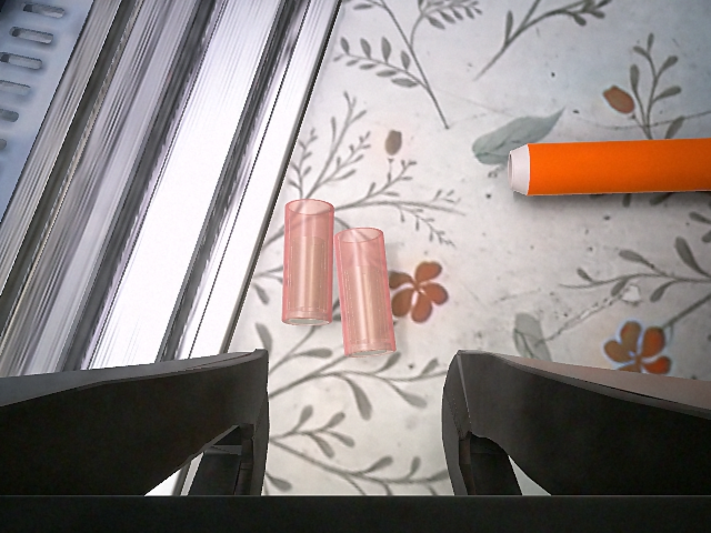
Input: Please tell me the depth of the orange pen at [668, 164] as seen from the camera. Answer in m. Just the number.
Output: 0.171
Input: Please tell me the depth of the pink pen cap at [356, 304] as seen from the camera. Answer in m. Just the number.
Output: 0.173
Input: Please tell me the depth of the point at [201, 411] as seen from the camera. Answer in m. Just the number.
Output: 0.062
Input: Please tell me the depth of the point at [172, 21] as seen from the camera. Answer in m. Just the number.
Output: 0.223
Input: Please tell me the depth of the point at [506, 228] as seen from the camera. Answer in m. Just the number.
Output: 0.189
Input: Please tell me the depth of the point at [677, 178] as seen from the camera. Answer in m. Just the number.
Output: 0.172
